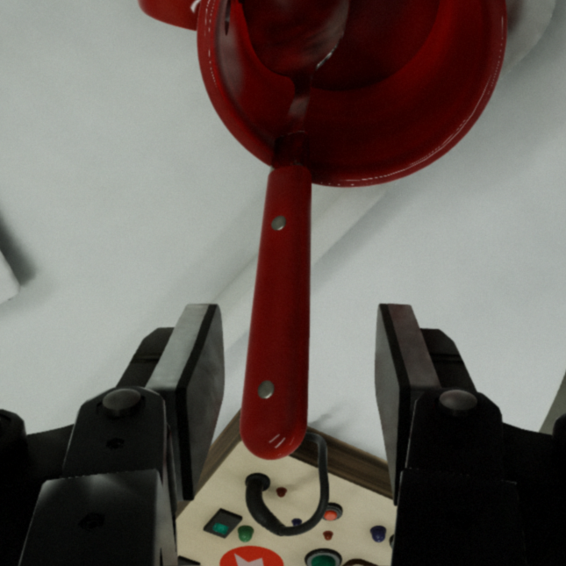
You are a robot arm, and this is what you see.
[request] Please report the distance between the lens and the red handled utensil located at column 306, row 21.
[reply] 247 mm.
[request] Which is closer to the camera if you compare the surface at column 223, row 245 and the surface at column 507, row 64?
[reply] The surface at column 507, row 64.
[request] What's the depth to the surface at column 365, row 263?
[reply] 340 mm.
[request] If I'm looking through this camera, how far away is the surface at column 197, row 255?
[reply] 335 mm.
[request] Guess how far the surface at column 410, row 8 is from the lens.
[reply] 262 mm.
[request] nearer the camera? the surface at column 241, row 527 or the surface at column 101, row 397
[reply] The surface at column 101, row 397.
